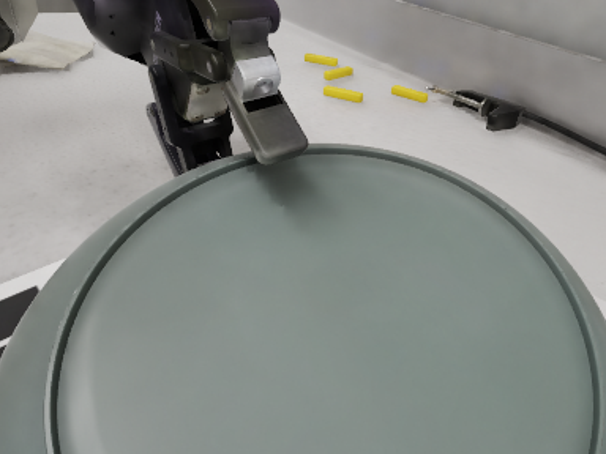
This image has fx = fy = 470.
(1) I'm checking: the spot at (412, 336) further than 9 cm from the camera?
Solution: yes
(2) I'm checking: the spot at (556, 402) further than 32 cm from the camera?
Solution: no
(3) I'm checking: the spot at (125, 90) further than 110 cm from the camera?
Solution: no
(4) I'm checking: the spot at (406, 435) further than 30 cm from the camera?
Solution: no
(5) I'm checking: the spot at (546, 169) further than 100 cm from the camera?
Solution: no
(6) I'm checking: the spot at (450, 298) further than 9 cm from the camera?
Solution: yes
